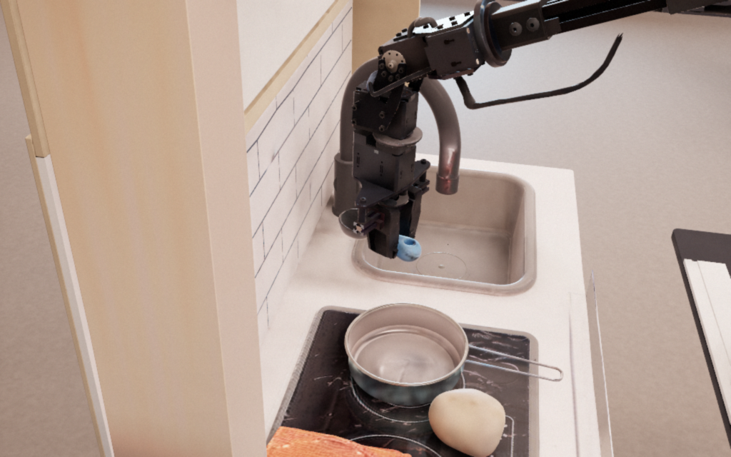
Distance of the spot at pixel (x=470, y=408) from the lens?
532 millimeters, roughly.
Compared with the spot at pixel (x=18, y=173), is the beige potato at pixel (x=461, y=429) closer to the camera? Write 1 for yes and 0 for no.
1
How much is the distance from the beige potato at pixel (x=461, y=429) to the silver metal pan at pixel (x=382, y=364)?
That's roughly 110 millimeters.
How much distance separates the camera from the silver metal pan at pixel (x=382, y=364)?
Around 619 millimeters.
Which sits further from the lens, the spot at pixel (x=114, y=191) or the spot at pixel (x=418, y=343)?
I'd go with the spot at pixel (x=418, y=343).
Assess if the spot at pixel (x=703, y=452) is at a larger distance from the camera than the spot at pixel (x=212, y=275). Write 1 for yes and 0 for no.
1
How far off is the spot at pixel (x=612, y=176) from whoever took this picture?
It's roughly 2291 millimeters from the lens.
